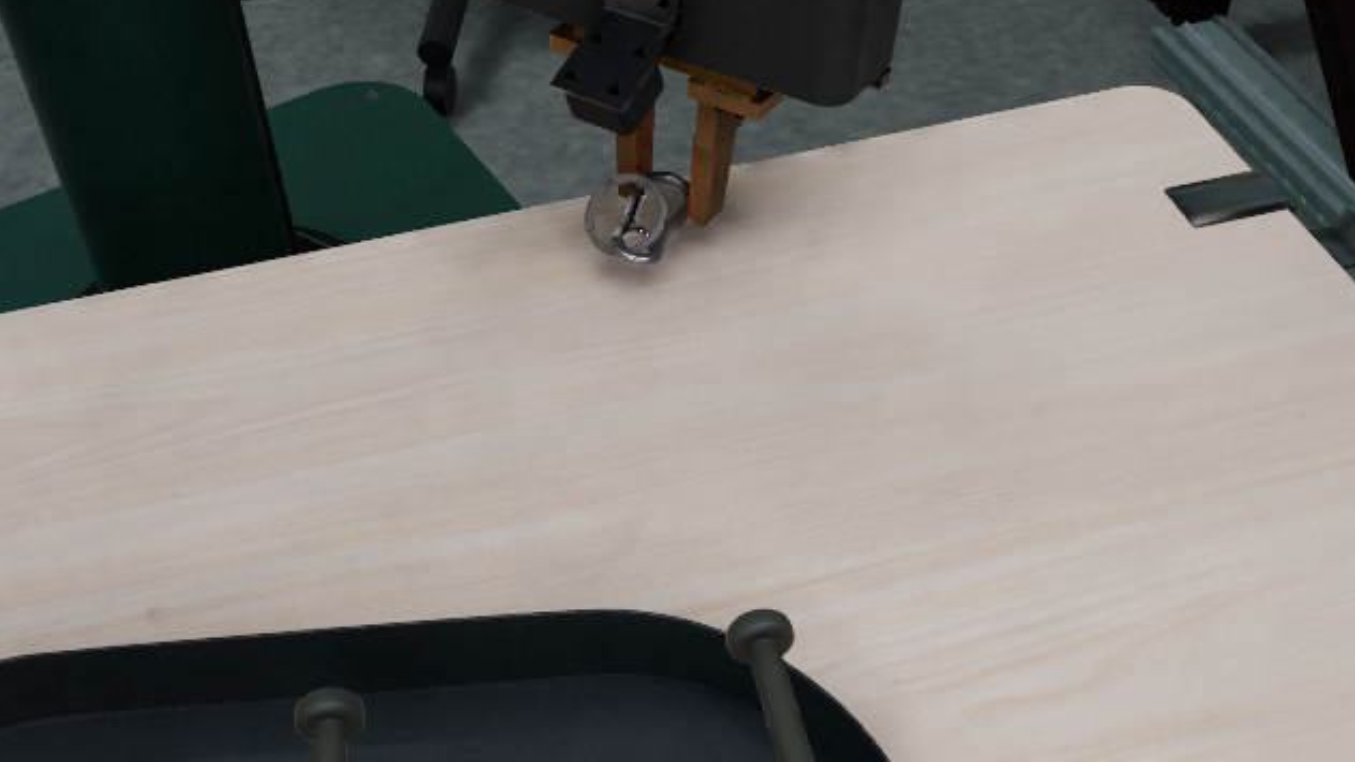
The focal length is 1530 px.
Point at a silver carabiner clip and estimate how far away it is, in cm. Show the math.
Position in the image: (638, 194)
Edges: (584, 218), (689, 218)
Apparent span = 689 − 584 = 105 px
True span ≈ 3.7 cm
Depth = focal length × true span / apparent span = 1530 × 3.7 / 105 = 53.9 cm
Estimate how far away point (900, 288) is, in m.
0.530
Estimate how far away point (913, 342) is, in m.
0.511
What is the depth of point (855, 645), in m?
0.427
